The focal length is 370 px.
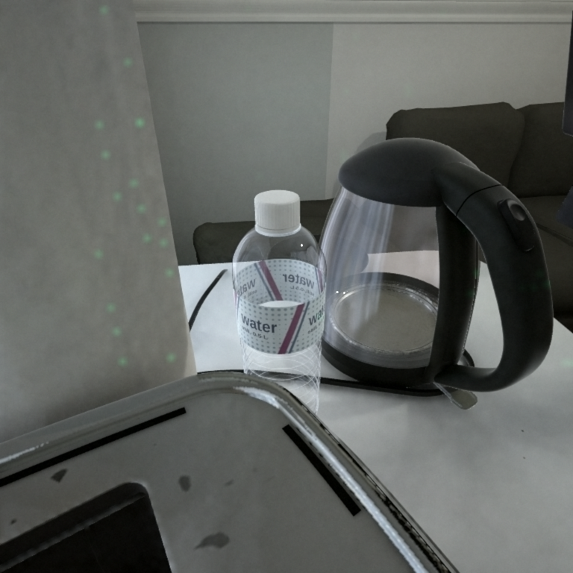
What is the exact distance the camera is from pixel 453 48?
1616mm

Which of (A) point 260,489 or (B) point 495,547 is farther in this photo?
(B) point 495,547

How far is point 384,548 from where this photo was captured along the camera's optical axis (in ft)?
0.246

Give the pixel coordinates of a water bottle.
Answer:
(272,306)

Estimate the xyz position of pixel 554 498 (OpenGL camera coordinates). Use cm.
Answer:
(18.8, -14.9, -25.8)

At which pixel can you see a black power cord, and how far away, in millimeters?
(424, 392), 334 millimeters

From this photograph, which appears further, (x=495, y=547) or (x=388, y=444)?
(x=388, y=444)

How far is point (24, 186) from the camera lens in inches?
3.36

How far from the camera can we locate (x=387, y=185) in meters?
0.264

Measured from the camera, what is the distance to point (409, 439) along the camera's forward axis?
0.299m

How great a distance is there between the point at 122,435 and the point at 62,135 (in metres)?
0.077

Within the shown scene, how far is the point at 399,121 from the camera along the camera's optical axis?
151.2cm

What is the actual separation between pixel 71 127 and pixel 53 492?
0.086 meters

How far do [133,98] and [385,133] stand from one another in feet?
6.136

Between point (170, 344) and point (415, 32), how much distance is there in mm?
1894

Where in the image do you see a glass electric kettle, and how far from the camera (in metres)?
(397, 241), 0.275 metres

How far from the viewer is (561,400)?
331 mm

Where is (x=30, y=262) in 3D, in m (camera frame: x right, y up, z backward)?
(-0.064, 0.006, -0.093)

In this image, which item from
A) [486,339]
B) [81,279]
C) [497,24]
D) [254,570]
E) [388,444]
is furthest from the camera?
[497,24]

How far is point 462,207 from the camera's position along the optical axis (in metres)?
0.245
